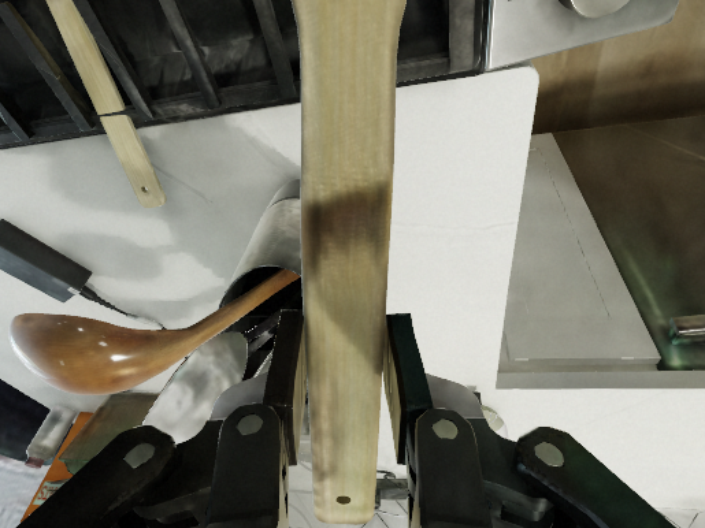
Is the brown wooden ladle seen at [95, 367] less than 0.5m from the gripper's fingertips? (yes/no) Yes
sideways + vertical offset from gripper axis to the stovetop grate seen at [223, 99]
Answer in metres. Left: 0.092m, up: 0.036m
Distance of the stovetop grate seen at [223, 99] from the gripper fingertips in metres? 0.253m
